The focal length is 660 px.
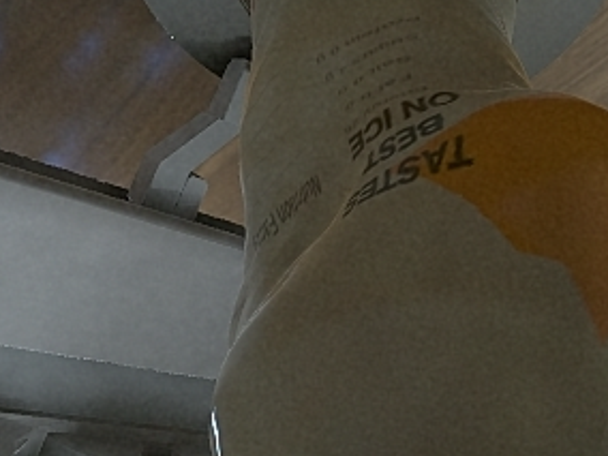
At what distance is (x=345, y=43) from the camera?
11.2 centimetres

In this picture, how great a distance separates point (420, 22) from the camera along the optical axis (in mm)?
106

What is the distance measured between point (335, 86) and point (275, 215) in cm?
2.5

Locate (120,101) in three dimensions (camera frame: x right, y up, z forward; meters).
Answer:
(-0.071, 0.054, 0.298)

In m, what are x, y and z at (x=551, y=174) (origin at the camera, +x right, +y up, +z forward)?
(0.032, 0.007, 0.079)

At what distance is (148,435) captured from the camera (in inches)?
7.62

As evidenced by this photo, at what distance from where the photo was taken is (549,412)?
0.071 meters

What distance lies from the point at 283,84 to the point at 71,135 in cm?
22.1

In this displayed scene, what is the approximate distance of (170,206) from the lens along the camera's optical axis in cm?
18.8

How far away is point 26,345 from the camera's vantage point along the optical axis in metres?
0.177

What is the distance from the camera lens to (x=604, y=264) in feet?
0.259

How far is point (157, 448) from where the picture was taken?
0.193m

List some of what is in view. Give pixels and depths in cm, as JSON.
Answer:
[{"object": "bottle", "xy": [497, 275], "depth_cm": 7.5}]
